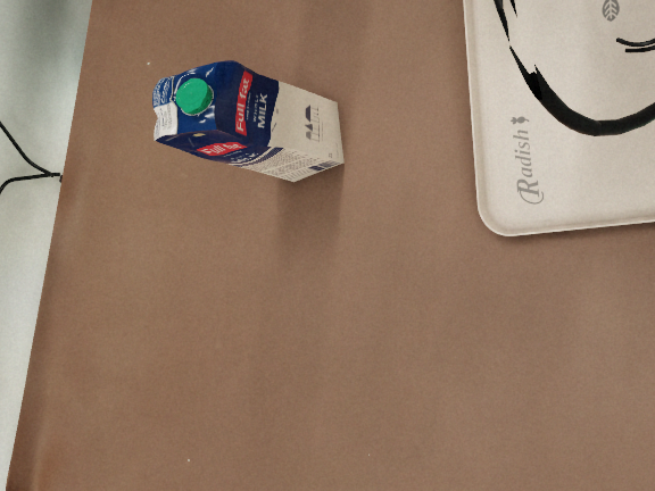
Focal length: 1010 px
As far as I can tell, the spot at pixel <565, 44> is 0.946m from the camera.
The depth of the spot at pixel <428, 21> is 1.048m.
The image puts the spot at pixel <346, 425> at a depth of 1.044m.
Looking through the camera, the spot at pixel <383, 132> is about 1.061m away.
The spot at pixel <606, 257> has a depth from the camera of 0.919m.
